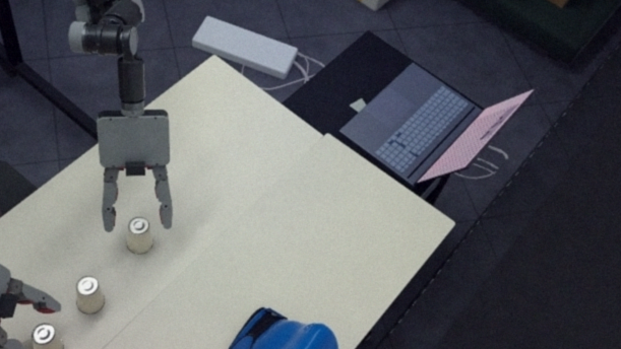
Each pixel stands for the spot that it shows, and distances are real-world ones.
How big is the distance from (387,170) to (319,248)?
0.459 metres

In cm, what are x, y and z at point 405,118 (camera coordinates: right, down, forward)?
(28.5, -17.0, 223.4)

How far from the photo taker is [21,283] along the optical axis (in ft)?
4.647

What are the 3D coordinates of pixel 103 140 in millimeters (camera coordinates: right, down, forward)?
(-425, -70, 1498)

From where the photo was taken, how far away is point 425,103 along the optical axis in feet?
7.471

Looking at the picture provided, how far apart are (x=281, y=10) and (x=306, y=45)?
226mm

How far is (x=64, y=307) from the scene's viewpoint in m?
1.583

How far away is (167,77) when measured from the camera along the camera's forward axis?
297.5 cm

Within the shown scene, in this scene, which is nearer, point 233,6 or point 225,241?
point 225,241

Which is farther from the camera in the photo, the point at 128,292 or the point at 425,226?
the point at 425,226

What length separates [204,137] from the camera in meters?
1.893

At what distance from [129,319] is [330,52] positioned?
1878 millimetres

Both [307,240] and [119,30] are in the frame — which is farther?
[307,240]

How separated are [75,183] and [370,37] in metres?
1.119

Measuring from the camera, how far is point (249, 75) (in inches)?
120.13

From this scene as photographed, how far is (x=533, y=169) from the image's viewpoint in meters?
3.013

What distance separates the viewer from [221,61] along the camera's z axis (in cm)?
204.5
